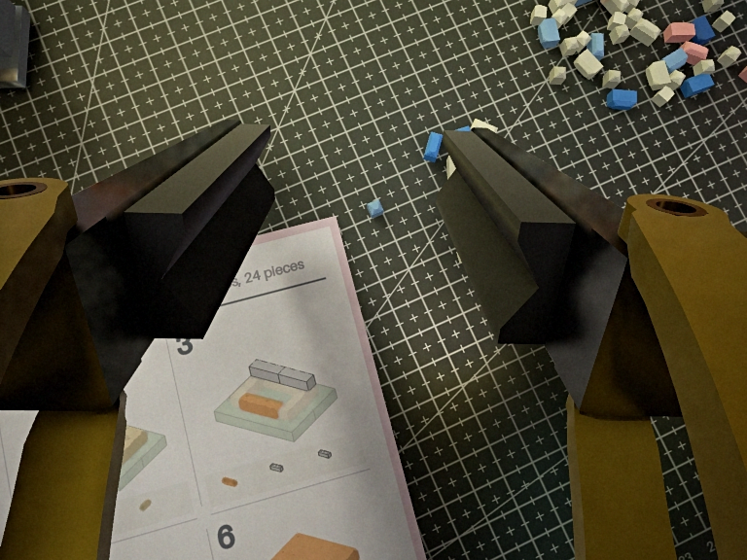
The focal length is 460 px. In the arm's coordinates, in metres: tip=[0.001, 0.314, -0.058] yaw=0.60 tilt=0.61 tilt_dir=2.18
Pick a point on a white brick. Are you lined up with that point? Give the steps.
White brick: pixel (657, 70)
Going straight down, the gripper lands at: (356, 191)
Error right in the image ≈ 0.100 m
Error up in the image ≈ 0.043 m
Image right, in the arm's axes = (cos(yaw), sin(yaw)) = (cos(0.60), sin(0.60)) = (0.825, 0.565)
Image up, in the arm's axes = (-sin(yaw), cos(yaw)) = (-0.565, 0.825)
Move = error right × image right + error up × image up = 0.100 × (0.825, 0.565) + 0.043 × (-0.565, 0.825) = (0.058, 0.092) m
New position = tip + move = (0.001, 0.314) + (0.058, 0.092) = (0.059, 0.406) m
Distance to move = √(0.058² + 0.092²) = 0.109 m
Lined up (within 0.02 m)? 0.109 ≥ 0.02, so no
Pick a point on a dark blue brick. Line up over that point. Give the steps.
Dark blue brick: pixel (700, 37)
Going straight down, the gripper lands at: (356, 191)
Error right in the image ≈ 0.115 m
Error up in the image ≈ 0.055 m
Image right, in the arm's axes = (cos(yaw), sin(yaw)) = (cos(0.60), sin(0.60)) = (0.825, 0.565)
Image up, in the arm's axes = (-sin(yaw), cos(yaw)) = (-0.565, 0.825)
Move = error right × image right + error up × image up = 0.115 × (0.825, 0.565) + 0.055 × (-0.565, 0.825) = (0.064, 0.110) m
New position = tip + move = (0.001, 0.314) + (0.064, 0.110) = (0.065, 0.424) m
Distance to move = √(0.064² + 0.110²) = 0.127 m
Lined up before the move (within 0.02 m)? 0.127 ≥ 0.02, so no
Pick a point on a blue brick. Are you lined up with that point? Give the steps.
Blue brick: pixel (615, 100)
Going straight down, the gripper lands at: (356, 191)
Error right in the image ≈ 0.085 m
Error up in the image ≈ 0.032 m
Image right, in the arm's axes = (cos(yaw), sin(yaw)) = (cos(0.60), sin(0.60)) = (0.825, 0.565)
Image up, in the arm's axes = (-sin(yaw), cos(yaw)) = (-0.565, 0.825)
Move = error right × image right + error up × image up = 0.085 × (0.825, 0.565) + 0.032 × (-0.565, 0.825) = (0.052, 0.074) m
New position = tip + move = (0.001, 0.314) + (0.052, 0.074) = (0.053, 0.388) m
Distance to move = √(0.052² + 0.074²) = 0.090 m
Lined up (within 0.02 m)? 0.090 ≥ 0.02, so no
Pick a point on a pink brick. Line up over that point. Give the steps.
Pink brick: pixel (679, 30)
Going straight down, the gripper lands at: (356, 191)
Error right in the image ≈ 0.109 m
Error up in the image ≈ 0.058 m
Image right, in the arm's axes = (cos(yaw), sin(yaw)) = (cos(0.60), sin(0.60)) = (0.825, 0.565)
Image up, in the arm's axes = (-sin(yaw), cos(yaw)) = (-0.565, 0.825)
Move = error right × image right + error up × image up = 0.109 × (0.825, 0.565) + 0.058 × (-0.565, 0.825) = (0.057, 0.109) m
New position = tip + move = (0.001, 0.314) + (0.057, 0.109) = (0.058, 0.423) m
Distance to move = √(0.057² + 0.109²) = 0.123 m
Lined up before the move (within 0.02 m)? 0.123 ≥ 0.02, so no
